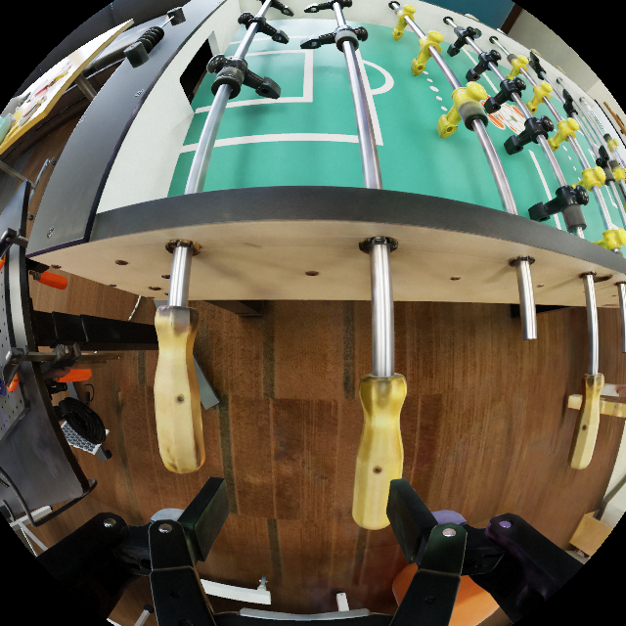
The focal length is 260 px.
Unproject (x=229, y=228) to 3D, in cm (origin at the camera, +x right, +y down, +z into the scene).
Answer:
(-5.4, -5.5, 15.3)

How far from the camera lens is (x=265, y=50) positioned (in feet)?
1.002

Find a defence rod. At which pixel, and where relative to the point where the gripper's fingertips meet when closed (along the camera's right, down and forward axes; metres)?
(380, 420), offset (0.046, -0.014, 0.053)

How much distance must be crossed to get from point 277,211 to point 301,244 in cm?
4.2

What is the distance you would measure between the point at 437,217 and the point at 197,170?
0.628ft

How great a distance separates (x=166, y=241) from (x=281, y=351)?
2.745 feet

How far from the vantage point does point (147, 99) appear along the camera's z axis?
0.545 ft

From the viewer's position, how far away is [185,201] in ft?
0.478

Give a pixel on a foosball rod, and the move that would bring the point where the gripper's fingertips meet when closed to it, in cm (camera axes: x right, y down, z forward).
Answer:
(187, 412), offset (-8.5, -1.6, 5.3)

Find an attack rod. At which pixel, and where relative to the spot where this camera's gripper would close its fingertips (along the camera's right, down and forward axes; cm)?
[476, 123], offset (19.5, -30.7, 9.6)

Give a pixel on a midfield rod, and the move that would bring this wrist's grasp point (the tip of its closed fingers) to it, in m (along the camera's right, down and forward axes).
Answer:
(573, 218), offset (0.335, -0.205, 0.086)

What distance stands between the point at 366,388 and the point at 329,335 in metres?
0.827

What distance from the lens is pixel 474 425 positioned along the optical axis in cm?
94.3

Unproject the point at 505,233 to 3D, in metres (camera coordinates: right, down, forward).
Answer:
(0.146, -0.060, 0.149)

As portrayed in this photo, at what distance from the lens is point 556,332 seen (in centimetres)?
100.1

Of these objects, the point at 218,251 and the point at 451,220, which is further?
the point at 218,251

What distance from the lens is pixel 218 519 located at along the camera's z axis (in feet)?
0.249

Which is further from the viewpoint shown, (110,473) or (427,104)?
(110,473)

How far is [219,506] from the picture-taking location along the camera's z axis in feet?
0.262

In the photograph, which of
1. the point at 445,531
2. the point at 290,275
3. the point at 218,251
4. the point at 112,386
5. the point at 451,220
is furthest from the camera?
the point at 112,386

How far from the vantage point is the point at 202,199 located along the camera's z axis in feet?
0.479
